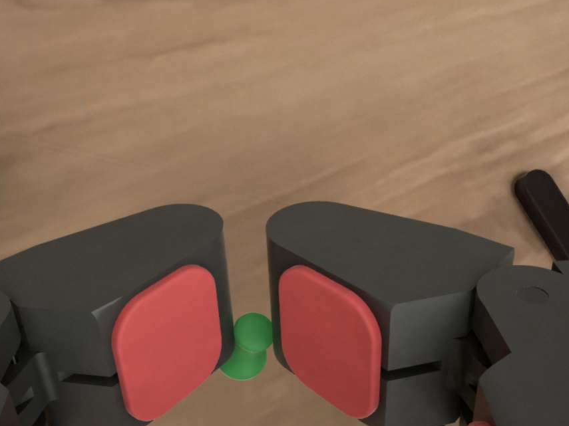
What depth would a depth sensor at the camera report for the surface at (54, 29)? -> 362 mm.
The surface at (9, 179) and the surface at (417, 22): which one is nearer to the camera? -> The surface at (9, 179).
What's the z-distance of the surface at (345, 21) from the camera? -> 430 mm.
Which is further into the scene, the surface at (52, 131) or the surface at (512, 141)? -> The surface at (512, 141).
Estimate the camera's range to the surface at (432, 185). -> 412 mm.
